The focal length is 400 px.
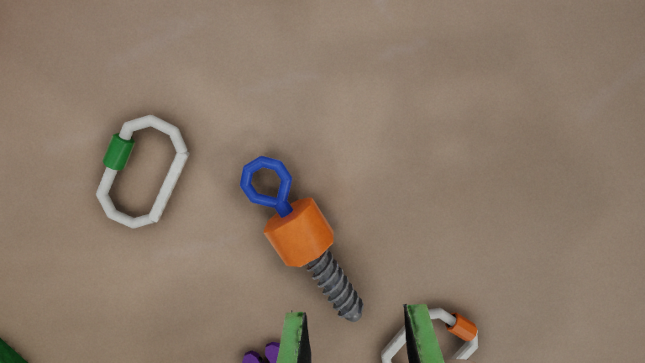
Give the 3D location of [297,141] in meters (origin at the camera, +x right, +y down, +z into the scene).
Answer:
(-0.012, -0.019, 0.190)

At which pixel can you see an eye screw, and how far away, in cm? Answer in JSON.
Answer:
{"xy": [291, 230], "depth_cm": 17.5}

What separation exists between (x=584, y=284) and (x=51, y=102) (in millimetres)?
281

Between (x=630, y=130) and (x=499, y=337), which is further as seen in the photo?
(x=499, y=337)

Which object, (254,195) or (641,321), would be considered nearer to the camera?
(254,195)

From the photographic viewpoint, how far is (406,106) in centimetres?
18.3

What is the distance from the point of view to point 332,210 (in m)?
0.20

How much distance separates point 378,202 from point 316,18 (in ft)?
0.30

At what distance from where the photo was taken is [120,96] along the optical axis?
18.6 centimetres

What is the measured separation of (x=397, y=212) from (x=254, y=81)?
0.09 meters

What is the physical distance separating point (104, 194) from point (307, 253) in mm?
105

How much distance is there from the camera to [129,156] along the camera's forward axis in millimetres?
195

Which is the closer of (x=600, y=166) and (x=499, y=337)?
(x=600, y=166)

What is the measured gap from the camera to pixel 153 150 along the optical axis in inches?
7.62

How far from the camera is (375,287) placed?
0.21 metres

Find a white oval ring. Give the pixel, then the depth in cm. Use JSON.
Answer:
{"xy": [119, 141], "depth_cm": 18.2}

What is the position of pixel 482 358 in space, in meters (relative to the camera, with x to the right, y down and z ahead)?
(0.090, 0.099, 0.223)

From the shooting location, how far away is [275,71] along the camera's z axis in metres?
0.18

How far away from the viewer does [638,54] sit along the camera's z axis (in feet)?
0.56
